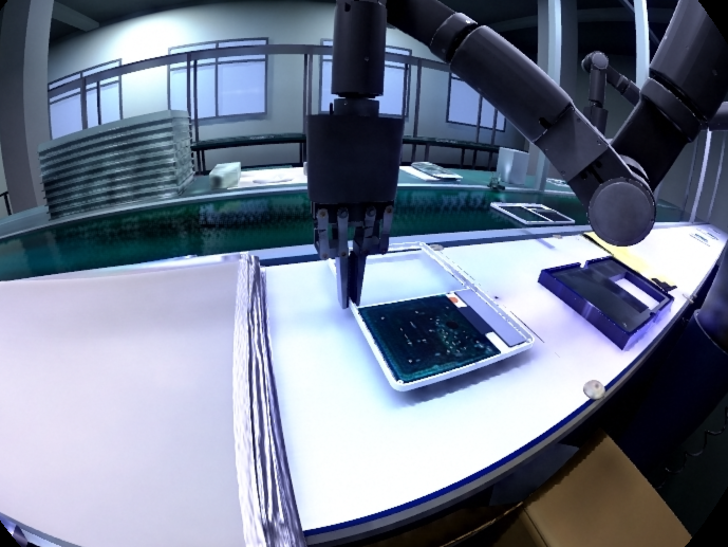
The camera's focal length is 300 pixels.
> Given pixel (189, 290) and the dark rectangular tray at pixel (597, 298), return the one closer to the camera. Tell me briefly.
It's pixel (189, 290).
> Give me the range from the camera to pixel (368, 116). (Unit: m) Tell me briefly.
Close to 0.234 meters.
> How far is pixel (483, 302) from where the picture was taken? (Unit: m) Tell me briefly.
About 0.353 meters.
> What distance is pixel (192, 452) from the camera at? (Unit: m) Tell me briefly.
Estimated at 0.157 meters.
